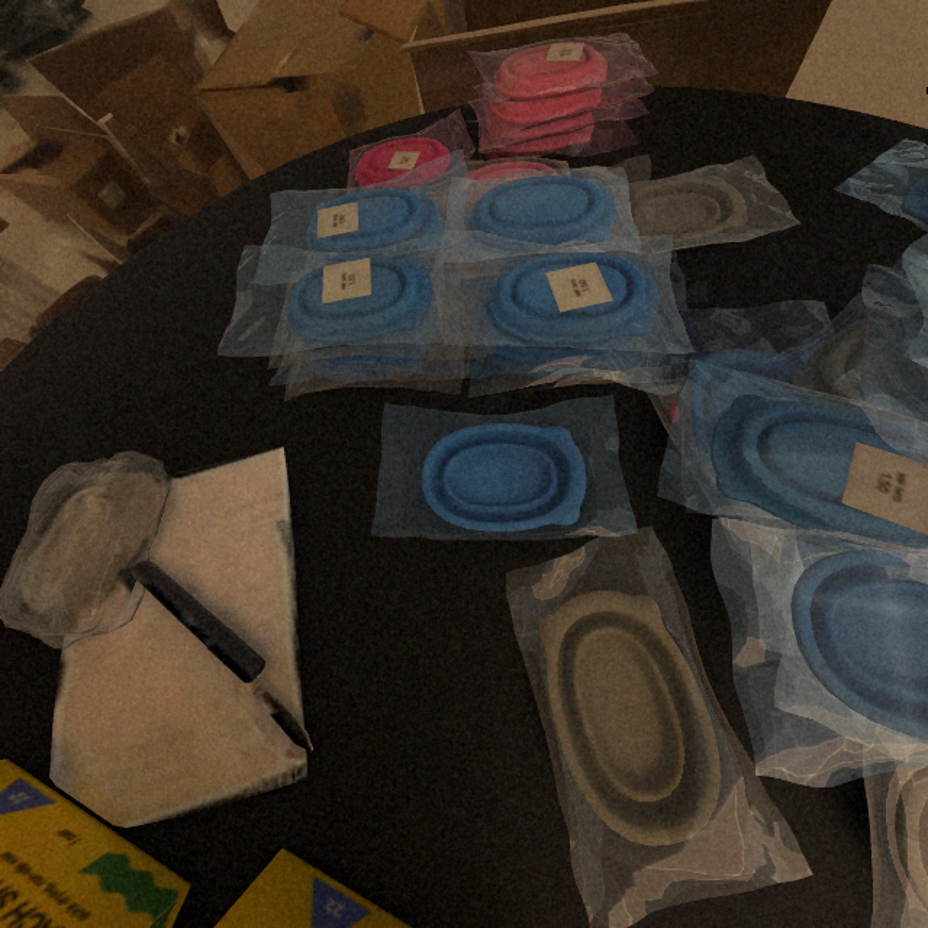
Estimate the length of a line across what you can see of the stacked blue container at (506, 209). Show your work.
Real size ≈ 16.0 cm
Edge pixels: (461, 216), (629, 200)
Size in the image = √((629 − 461)² + (216 − 200)²) = 169 px
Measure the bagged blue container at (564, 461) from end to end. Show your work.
Real size ≈ 20.9 cm
Edge pixels: (378, 473), (620, 465)
Size in the image = √((620 − 378)² + (473 − 465)²) = 242 px
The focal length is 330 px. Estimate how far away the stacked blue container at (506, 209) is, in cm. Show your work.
Depth = focal length × real size / size in the image = 330 × 16.0 / 169 = 31.2 cm
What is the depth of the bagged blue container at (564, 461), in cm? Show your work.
Depth = focal length × real size / size in the image = 330 × 20.9 / 242 = 28.5 cm
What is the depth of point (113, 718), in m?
0.260
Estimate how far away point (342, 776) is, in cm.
23.3
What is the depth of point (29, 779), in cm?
24.9
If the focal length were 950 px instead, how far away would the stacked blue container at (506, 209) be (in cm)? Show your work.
Depth = focal length × real size / size in the image = 950 × 16.0 / 169 = 89.9 cm
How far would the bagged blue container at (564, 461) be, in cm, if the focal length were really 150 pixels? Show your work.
Depth = focal length × real size / size in the image = 150 × 20.9 / 242 = 13.0 cm
